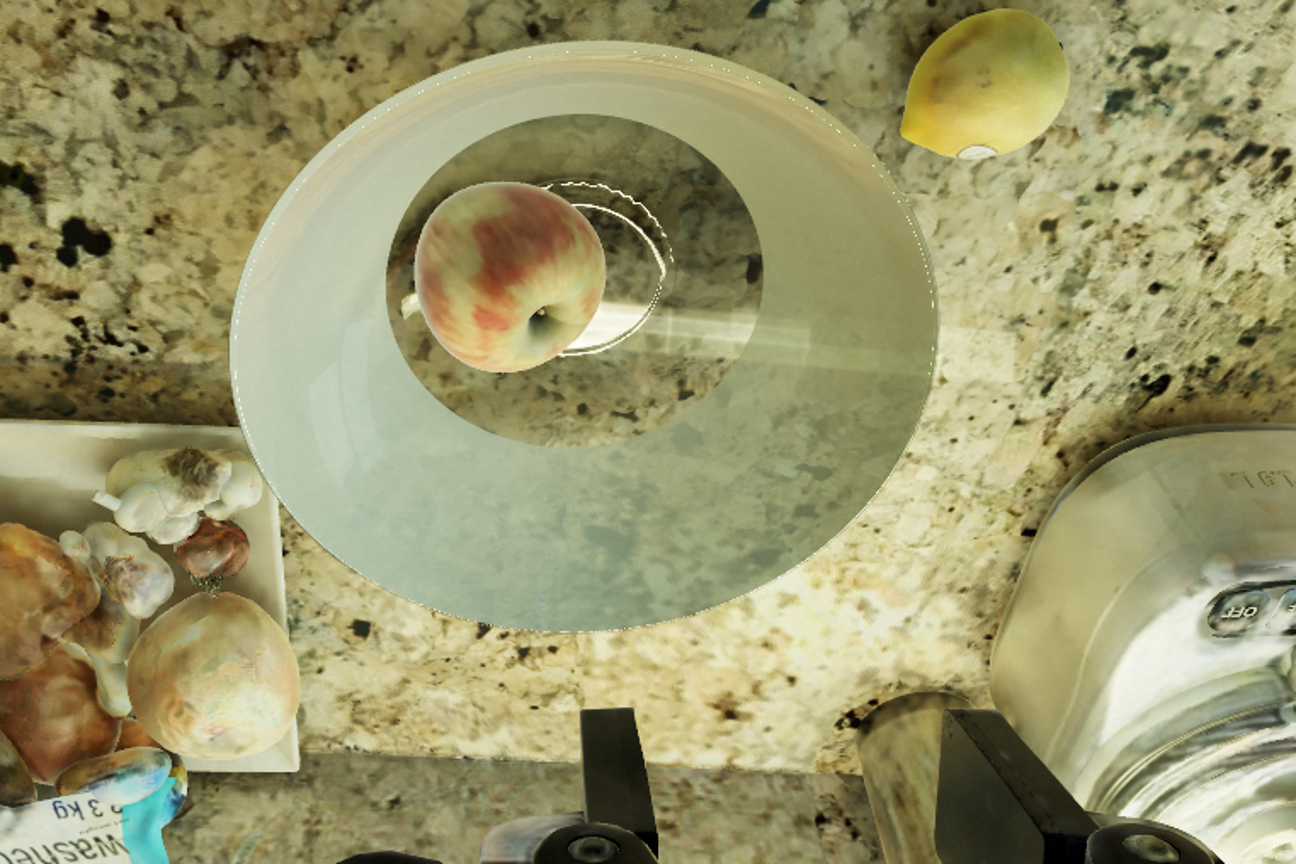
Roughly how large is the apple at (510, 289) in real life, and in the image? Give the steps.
True span ≈ 8.1 cm
Opposite edges: (510, 181), (510, 372)
Span in pixels = 372 − 181 = 191 px
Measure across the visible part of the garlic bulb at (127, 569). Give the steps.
True span ≈ 6.0 cm
Opposite edges: (83, 525), (161, 603)
Span in pixels = √((161 − 83)² + (603 − 525)²) = 110 px
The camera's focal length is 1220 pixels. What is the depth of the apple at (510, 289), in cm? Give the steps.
Depth = focal length × true span / span in pixels = 1220 × 8.1 / 191 = 51.7 cm
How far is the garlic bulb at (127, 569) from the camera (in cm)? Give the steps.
Depth = focal length × true span / span in pixels = 1220 × 6.0 / 110 = 66.5 cm
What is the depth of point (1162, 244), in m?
0.60
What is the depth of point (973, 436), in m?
0.67
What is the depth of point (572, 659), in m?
0.77
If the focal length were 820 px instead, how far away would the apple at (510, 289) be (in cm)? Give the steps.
Depth = focal length × true span / span in pixels = 820 × 8.1 / 191 = 34.8 cm
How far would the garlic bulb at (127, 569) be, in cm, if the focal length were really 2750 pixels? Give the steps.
Depth = focal length × true span / span in pixels = 2750 × 6.0 / 110 = 150.0 cm
